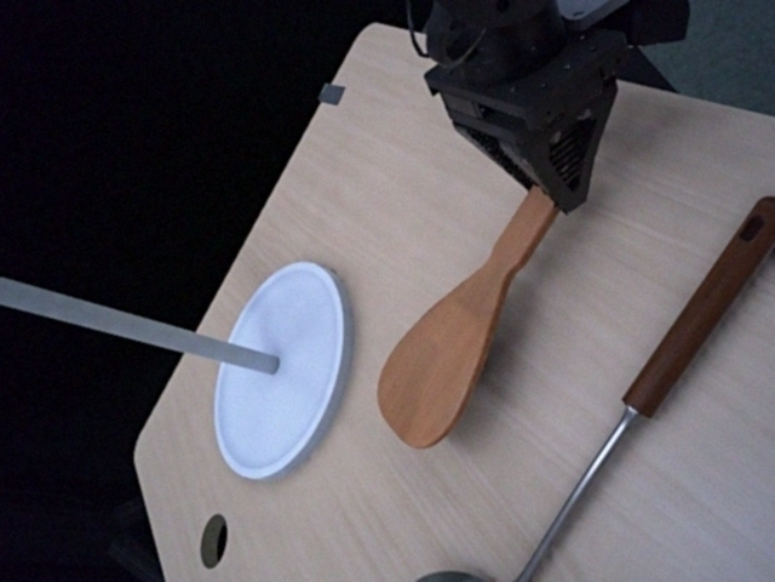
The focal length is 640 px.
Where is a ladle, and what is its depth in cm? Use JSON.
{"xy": [672, 354], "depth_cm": 32.5}
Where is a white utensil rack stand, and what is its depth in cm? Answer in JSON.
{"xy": [286, 351], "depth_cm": 60.5}
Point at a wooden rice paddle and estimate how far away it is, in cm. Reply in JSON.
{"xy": [413, 391], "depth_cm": 41.7}
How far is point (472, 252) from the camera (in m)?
0.479
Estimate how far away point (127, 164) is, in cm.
152.7
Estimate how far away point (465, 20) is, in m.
0.236
